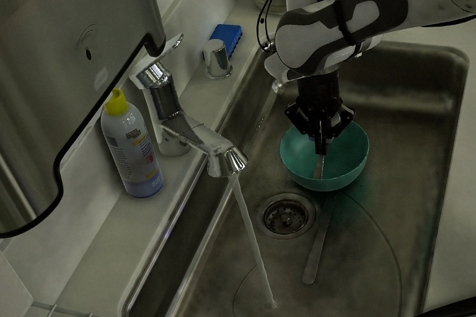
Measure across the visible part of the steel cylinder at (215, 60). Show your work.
Physical size ≈ 8.0 cm
Edges: (208, 40), (222, 80)
Apparent size = √((222 - 208)² + (80 - 40)²) = 42 px
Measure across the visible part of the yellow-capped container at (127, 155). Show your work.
Physical size ≈ 6.3 cm
Edges: (112, 157), (151, 144)
Apparent size = √((151 - 112)² + (157 - 144)²) = 41 px
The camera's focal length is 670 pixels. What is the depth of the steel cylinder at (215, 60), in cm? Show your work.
Depth = focal length × physical size / apparent size = 670 × 8.0 / 42 = 127.6 cm
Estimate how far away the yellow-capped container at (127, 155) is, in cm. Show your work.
Depth = focal length × physical size / apparent size = 670 × 6.3 / 41 = 103.0 cm
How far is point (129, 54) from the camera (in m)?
0.707
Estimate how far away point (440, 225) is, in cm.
101.4
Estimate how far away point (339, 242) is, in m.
1.189
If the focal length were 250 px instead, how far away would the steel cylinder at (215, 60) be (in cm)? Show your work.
Depth = focal length × physical size / apparent size = 250 × 8.0 / 42 = 47.6 cm
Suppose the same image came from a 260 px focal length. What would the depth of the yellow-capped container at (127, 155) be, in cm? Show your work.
Depth = focal length × physical size / apparent size = 260 × 6.3 / 41 = 40.0 cm
